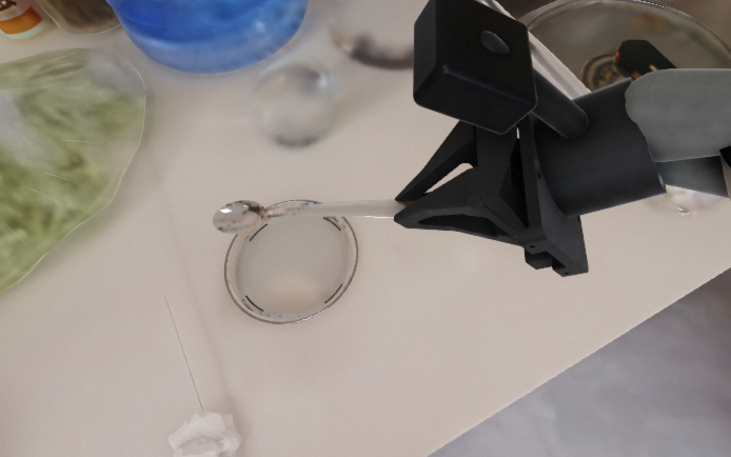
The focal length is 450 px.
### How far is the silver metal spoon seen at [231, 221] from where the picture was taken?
31.4 cm.

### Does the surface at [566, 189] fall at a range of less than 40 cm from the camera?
yes

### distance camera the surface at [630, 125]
Depth: 17.5 cm.

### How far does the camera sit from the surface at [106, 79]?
About 42.9 cm from the camera.

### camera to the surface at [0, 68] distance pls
Roughly 42.0 cm.

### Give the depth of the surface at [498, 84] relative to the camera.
Depth: 14.8 cm.

